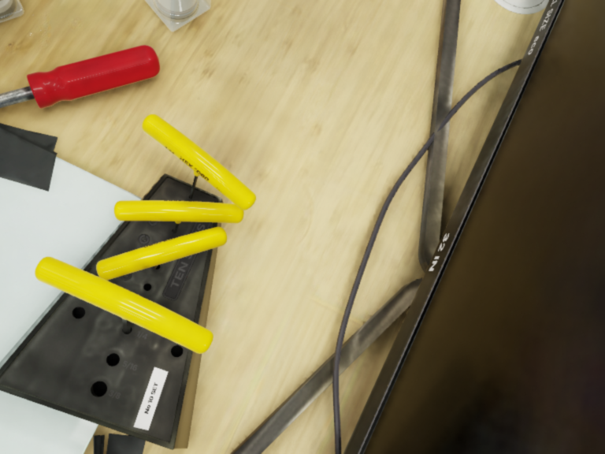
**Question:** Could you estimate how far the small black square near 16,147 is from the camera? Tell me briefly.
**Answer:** The range from the camera to the small black square near 16,147 is 500 mm.

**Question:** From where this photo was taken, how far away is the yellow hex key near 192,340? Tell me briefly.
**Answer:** The distance from the camera to the yellow hex key near 192,340 is 348 mm.

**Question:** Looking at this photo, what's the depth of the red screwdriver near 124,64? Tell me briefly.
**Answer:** From the lens, the red screwdriver near 124,64 is about 509 mm away.

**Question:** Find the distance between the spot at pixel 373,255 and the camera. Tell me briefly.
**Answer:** Looking through the camera, the spot at pixel 373,255 is about 550 mm away.

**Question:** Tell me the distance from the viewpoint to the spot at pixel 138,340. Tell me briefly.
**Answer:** The depth of the spot at pixel 138,340 is 455 mm.

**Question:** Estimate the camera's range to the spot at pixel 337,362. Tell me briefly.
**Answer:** The range from the camera to the spot at pixel 337,362 is 494 mm.

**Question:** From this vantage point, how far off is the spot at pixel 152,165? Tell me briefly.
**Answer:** The distance between the lens and the spot at pixel 152,165 is 525 mm.

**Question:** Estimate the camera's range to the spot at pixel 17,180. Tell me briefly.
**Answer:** Measured from the camera, the spot at pixel 17,180 is 494 mm away.

